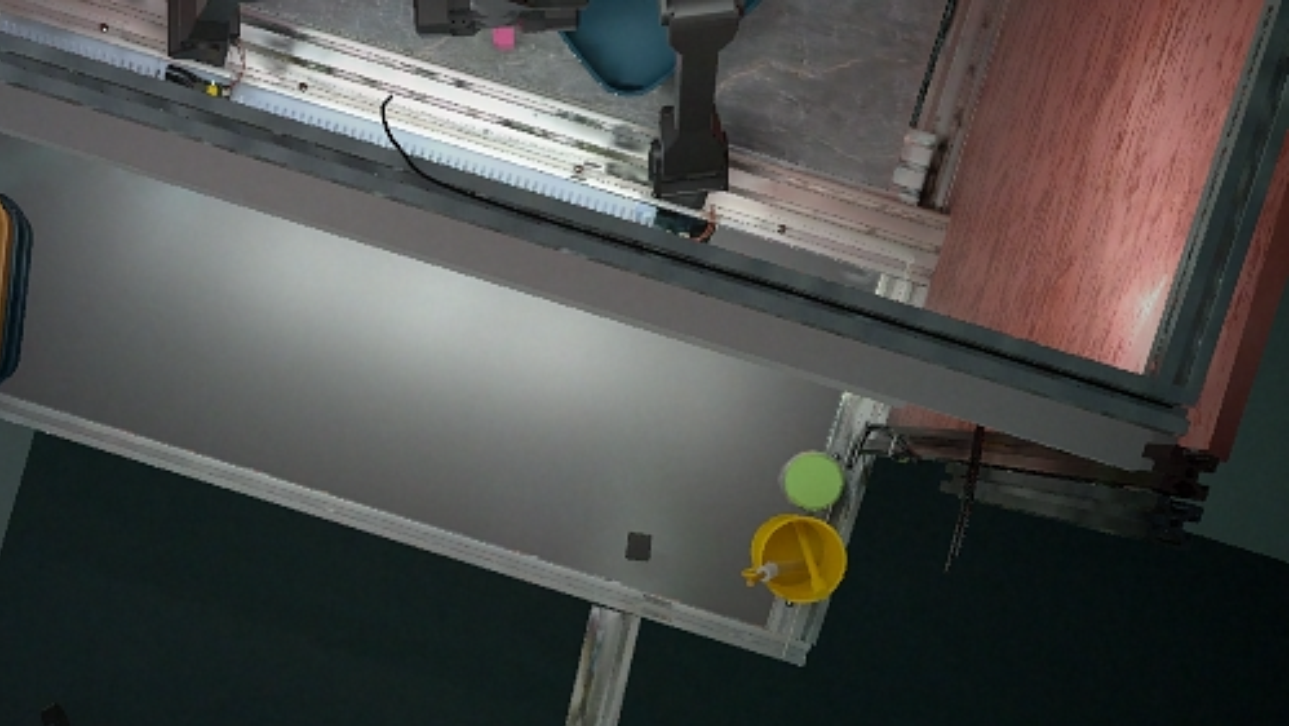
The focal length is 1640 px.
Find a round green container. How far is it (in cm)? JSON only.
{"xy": [799, 479], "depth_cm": 194.1}
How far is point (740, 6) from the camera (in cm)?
161.9
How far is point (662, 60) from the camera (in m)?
1.981
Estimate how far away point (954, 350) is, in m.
1.052
